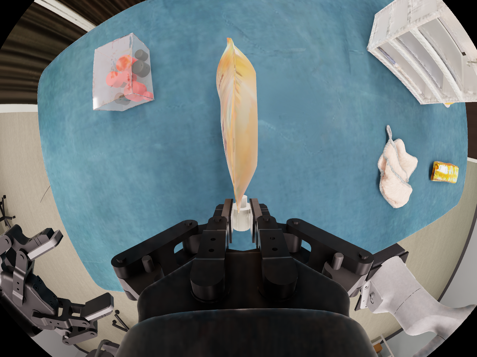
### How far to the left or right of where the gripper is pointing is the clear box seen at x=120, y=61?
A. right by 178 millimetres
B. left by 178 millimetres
B

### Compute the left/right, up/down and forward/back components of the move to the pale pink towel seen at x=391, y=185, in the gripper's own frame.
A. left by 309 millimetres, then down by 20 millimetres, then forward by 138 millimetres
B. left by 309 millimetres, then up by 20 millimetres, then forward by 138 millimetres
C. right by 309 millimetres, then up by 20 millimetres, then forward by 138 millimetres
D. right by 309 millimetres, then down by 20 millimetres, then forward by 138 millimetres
D

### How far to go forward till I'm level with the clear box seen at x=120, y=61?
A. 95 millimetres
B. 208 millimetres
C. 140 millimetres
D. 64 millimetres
A

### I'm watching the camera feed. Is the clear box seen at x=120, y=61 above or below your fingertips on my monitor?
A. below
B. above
B

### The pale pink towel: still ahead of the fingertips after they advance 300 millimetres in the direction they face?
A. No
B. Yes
A

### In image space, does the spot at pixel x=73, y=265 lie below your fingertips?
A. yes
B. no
A

